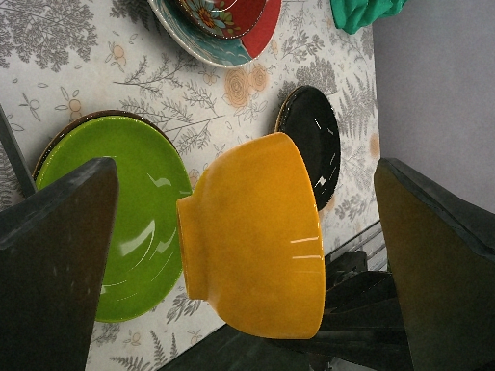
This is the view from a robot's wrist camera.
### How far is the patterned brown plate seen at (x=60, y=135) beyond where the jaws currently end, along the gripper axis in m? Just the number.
0.125

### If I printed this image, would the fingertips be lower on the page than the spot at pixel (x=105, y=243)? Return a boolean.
False

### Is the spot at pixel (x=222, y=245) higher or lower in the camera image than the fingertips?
Lower

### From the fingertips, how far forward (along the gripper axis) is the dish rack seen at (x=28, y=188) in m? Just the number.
0.036

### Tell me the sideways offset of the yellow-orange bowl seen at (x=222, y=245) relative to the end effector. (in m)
left by 0.014

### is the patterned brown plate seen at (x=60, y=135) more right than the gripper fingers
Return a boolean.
False

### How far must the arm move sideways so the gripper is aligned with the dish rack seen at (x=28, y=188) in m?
left by 0.099

